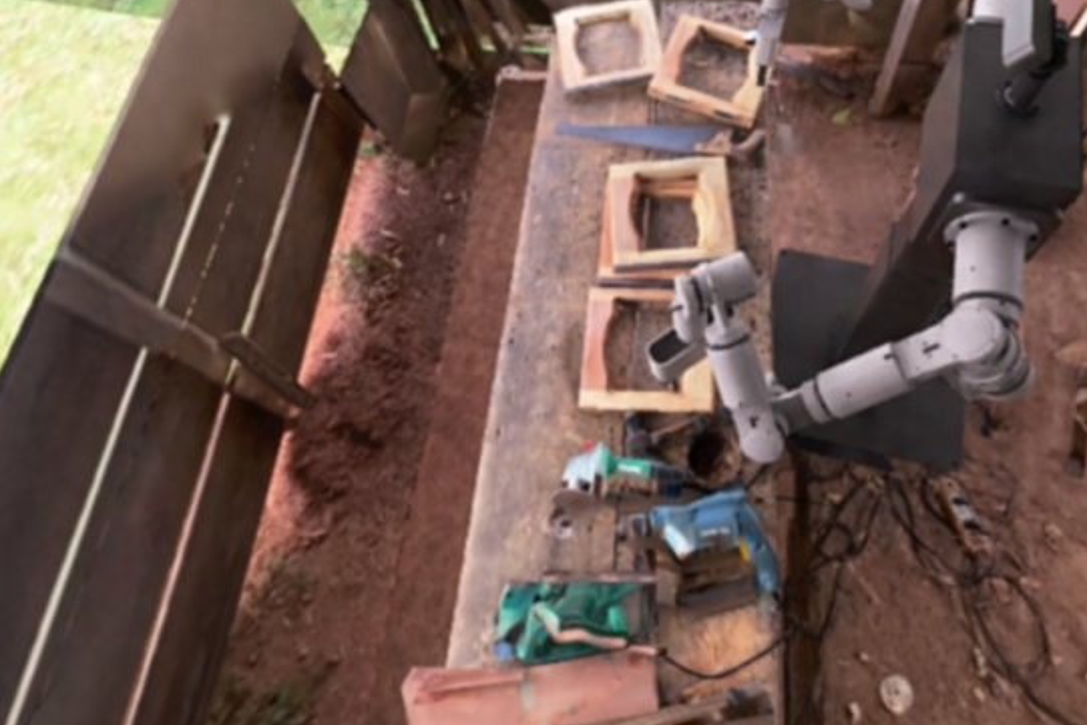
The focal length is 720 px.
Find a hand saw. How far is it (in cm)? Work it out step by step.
Location: (625, 135)
Edge pixels: (556, 125), (759, 148)
Apparent span = √((759 - 556)² + (148 - 125)²) = 204 px
Physical span ≈ 54.0 cm
Depth = focal length × physical span / apparent span = 720 × 54.0 / 204 = 190.6 cm
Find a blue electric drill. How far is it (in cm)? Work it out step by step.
Location: (706, 517)
Edge pixels: (700, 556), (728, 490)
Apparent span = √((728 - 700)² + (556 - 490)²) = 72 px
Physical span ≈ 13.6 cm
Depth = focal length × physical span / apparent span = 720 × 13.6 / 72 = 136.0 cm
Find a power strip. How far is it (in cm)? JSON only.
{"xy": [969, 511], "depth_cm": 205.6}
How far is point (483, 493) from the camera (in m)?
1.506
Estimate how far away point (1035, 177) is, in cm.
104.4
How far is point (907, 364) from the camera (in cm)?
102.3
